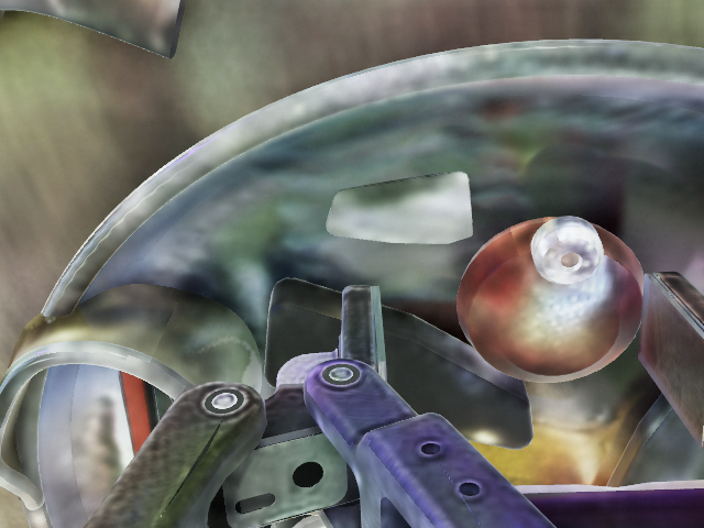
| the small pale grey slab offset above or below gripper aim (wrist camera) | 1.3 cm up |
| offset from gripper axis to the point at x=190, y=233 | 7.5 cm left, then 1.1 cm up |
| alignment offset from the gripper's centerline to the point at x=505, y=201 | 0.4 cm right, then 1.8 cm up |
| the small pale grey slab distance along gripper axis | 2.7 cm |
| delta to the point at x=510, y=204 (gripper frame) | 0.5 cm right, then 1.7 cm up, then 2.6 cm forward |
| fingertip plane to the point at x=505, y=201 | 2.6 cm |
